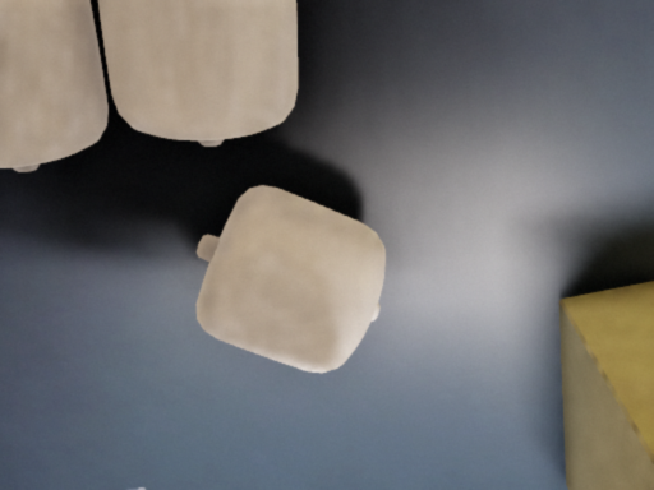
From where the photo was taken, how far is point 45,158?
110 mm

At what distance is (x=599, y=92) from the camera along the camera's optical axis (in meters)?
0.135

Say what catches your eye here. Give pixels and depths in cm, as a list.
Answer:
- beige cylinder (321, 262): 11.9 cm

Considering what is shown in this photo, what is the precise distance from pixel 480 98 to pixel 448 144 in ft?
0.038

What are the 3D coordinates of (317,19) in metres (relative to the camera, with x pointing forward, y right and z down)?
(0.128, -0.002, -0.045)

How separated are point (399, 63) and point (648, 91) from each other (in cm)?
5.3

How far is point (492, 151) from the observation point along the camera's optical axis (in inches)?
5.50

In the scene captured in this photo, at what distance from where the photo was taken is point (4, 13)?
9.8cm

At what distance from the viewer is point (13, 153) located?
0.106 m

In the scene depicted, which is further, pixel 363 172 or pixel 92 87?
pixel 363 172

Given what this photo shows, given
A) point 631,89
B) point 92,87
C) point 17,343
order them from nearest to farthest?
point 92,87, point 631,89, point 17,343

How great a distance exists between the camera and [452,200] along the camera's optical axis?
0.144 meters

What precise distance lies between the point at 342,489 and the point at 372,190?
0.089 meters

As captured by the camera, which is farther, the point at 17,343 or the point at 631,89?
the point at 17,343

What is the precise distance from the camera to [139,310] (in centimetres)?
15.5

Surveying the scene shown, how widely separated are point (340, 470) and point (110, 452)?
0.204 feet

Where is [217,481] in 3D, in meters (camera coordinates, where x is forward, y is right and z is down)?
(0.178, -0.030, 0.066)

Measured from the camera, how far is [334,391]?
16.6 centimetres
